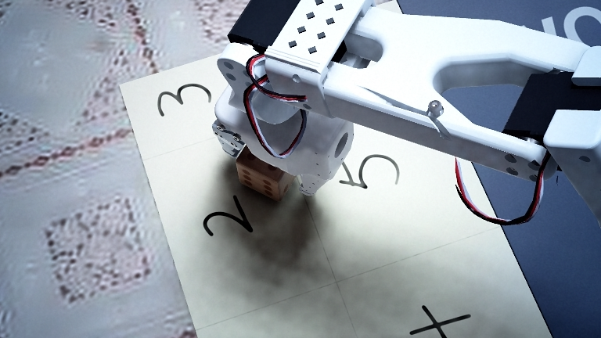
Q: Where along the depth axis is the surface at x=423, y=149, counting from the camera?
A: 65.3 centimeters
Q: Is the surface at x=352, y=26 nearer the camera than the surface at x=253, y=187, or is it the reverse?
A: the surface at x=352, y=26
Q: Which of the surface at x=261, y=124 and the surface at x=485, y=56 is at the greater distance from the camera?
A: the surface at x=261, y=124
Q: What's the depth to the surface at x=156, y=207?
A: 64.5 centimeters
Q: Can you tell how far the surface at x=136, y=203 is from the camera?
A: 64.7 centimeters
